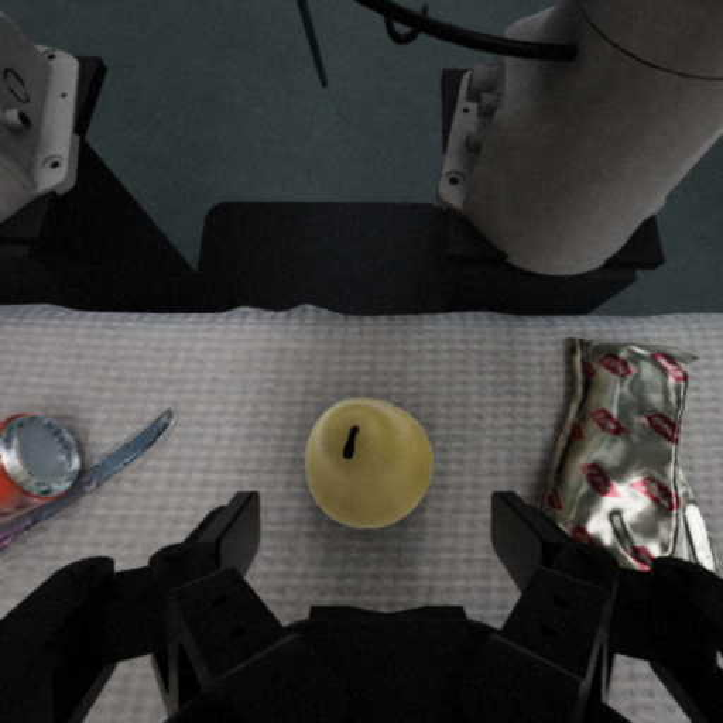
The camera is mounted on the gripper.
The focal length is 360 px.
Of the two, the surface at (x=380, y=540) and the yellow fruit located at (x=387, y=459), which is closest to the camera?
the yellow fruit located at (x=387, y=459)

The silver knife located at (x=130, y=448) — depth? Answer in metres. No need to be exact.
0.25 metres

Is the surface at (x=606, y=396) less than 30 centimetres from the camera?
yes

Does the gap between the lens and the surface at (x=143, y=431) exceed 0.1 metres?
yes

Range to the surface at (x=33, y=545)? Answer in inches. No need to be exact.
9 inches

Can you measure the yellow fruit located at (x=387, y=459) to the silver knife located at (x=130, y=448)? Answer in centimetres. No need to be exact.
19 centimetres

